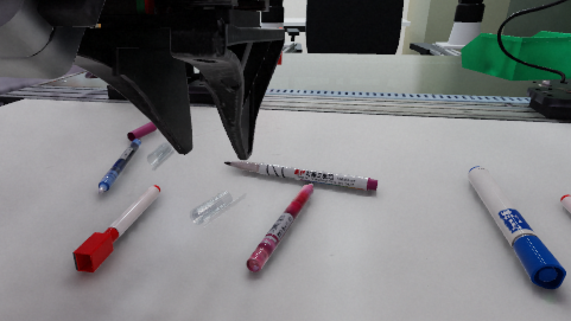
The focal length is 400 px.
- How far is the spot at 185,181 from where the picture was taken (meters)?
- Roughly 0.35 m from the viewpoint.
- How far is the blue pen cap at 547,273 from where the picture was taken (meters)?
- Roughly 0.23 m from the viewpoint.
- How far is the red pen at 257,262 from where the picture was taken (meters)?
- Roughly 0.23 m from the viewpoint.
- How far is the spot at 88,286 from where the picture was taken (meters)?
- Roughly 0.21 m from the viewpoint.
